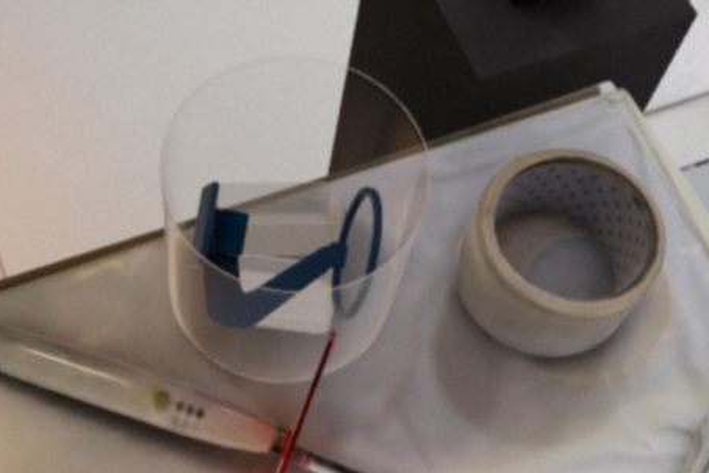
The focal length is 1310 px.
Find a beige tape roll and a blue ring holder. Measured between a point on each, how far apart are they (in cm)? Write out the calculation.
Beige tape roll: pixel (482, 270), depth ≈ 62.0 cm
Blue ring holder: pixel (310, 268), depth ≈ 62.6 cm
Offset in the image plane ≈ 8.2 cm
Depth offset = 62.6 - 62.0 = 0.6 cm
Straight-line distance = √(offset in the image plane² + depth offset²) = √(8.2² + 0.6²) = 8.2 cm
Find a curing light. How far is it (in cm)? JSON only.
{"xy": [216, 411], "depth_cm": 59.1}
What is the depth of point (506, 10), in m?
0.744
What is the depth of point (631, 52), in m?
0.761
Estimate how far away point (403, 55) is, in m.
0.820
